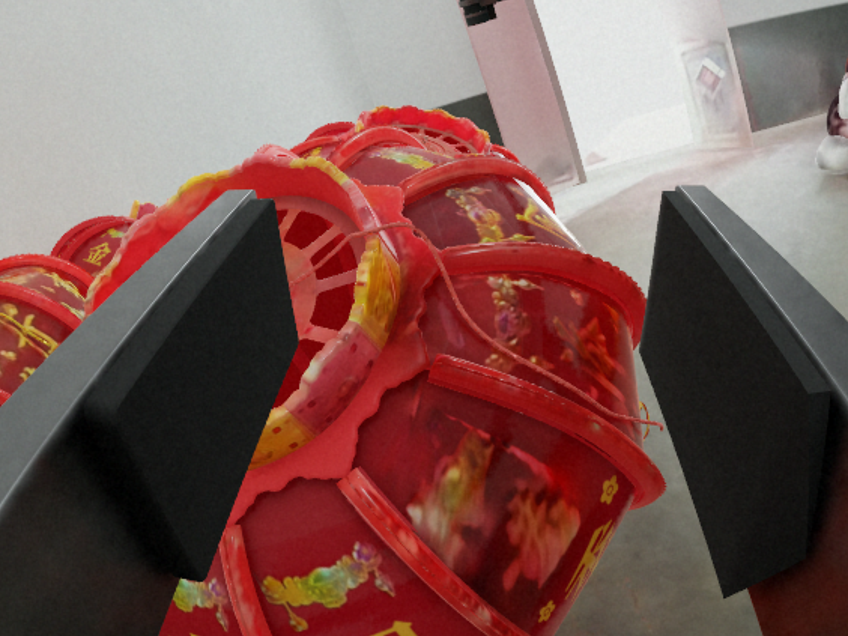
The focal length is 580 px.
Prompt: How far ahead along the tool axis is point <531, 370> from the TCP in centimetres? Number only.
Response: 22.6

Prompt: To aim at point <623, 322>, where should the TCP go, across and up or down in centimetres? Number only. Positive means right and down.
Response: (12.8, 22.5)

Prompt: To line the hand up with point <531, 370>, how far left or right, and how far up or down in centimetres? Number only. Count right and down as positive.
Response: (4.2, 19.6)

Prompt: In the camera on the hand, point <454, 630> is how much up or down from the gripper center line in centimetres? Number only. Count down as positive.
Response: 30.7

